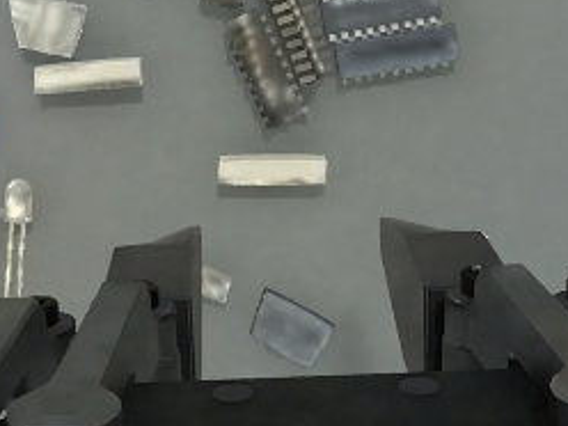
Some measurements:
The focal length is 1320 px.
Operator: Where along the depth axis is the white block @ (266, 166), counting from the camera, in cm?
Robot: Its depth is about 26.9 centimeters.
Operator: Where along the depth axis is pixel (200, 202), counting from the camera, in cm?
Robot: Its depth is about 27.7 centimeters.
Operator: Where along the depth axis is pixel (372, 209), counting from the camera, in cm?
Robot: Its depth is about 27.9 centimeters.
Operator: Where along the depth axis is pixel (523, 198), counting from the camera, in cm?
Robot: Its depth is about 27.9 centimeters.
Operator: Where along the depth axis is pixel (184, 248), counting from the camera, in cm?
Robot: Its depth is about 20.1 centimeters.
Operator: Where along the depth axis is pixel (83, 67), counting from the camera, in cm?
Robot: Its depth is about 26.3 centimeters.
